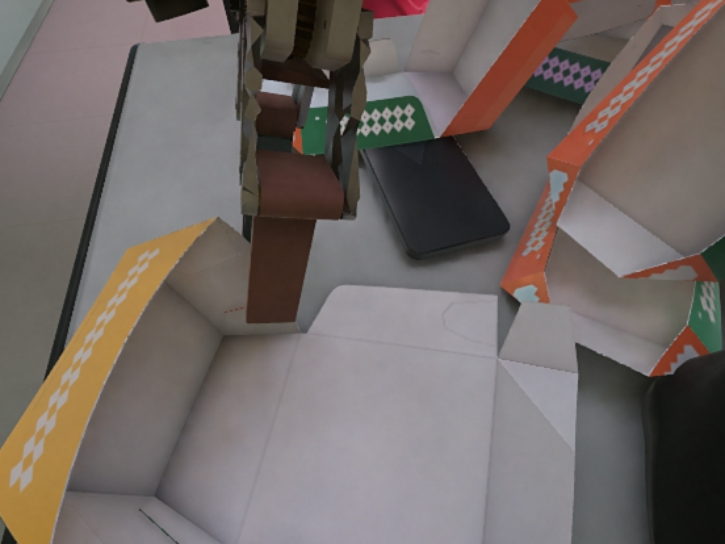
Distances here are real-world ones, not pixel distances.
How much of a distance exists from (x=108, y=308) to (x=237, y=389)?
9.6cm

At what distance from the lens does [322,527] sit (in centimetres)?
16.7

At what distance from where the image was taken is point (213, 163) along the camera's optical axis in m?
0.280

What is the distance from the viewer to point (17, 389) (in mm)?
945

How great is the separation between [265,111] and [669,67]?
21.9cm

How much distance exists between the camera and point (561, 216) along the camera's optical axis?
22.0 centimetres

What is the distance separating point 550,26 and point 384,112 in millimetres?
115

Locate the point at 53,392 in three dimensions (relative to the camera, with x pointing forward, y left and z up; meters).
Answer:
(0.105, 0.098, -0.038)

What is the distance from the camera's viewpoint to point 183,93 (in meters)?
0.321

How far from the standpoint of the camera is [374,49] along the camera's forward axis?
0.318 m

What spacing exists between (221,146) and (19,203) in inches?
61.59

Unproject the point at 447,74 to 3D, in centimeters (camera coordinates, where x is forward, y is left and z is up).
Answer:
(34.5, -7.7, 18.9)

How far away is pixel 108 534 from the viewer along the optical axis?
0.115m

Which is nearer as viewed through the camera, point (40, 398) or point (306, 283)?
point (40, 398)

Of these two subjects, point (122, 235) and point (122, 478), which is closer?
point (122, 478)

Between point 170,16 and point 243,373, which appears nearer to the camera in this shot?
point 170,16

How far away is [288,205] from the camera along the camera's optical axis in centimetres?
9.1
